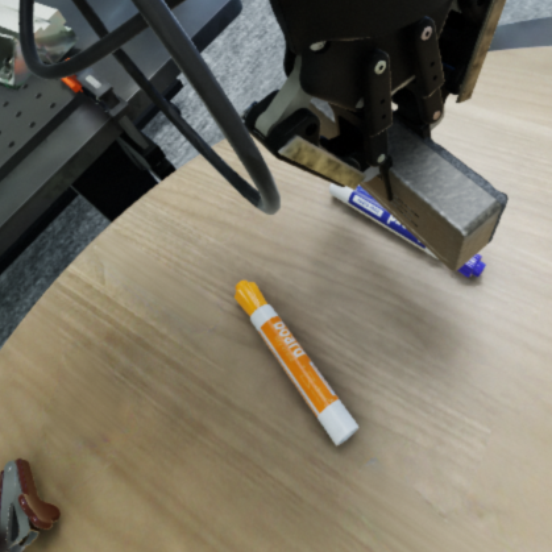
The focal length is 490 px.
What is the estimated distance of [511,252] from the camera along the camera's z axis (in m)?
0.354

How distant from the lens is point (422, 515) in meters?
0.322

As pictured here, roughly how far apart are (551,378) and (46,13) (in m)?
0.509

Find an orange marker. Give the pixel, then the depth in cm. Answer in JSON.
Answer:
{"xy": [340, 428], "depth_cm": 32.6}

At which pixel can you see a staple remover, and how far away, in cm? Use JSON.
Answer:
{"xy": [34, 515], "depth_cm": 33.5}

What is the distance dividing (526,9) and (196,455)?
1450 mm

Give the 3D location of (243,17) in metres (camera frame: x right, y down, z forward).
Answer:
(-0.107, -0.866, 1.471)

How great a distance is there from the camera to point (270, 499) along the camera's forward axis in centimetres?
34.0

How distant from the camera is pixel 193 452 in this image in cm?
35.7

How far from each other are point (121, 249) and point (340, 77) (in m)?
0.285

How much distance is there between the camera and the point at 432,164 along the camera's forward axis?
0.807ft

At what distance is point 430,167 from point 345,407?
0.169 m

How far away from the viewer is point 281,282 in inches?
14.98

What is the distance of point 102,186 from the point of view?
57.1 centimetres

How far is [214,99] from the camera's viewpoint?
0.323 feet

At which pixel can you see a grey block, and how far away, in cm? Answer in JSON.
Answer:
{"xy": [461, 214], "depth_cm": 23.5}

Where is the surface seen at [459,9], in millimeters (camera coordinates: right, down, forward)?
(85, -124, 207)
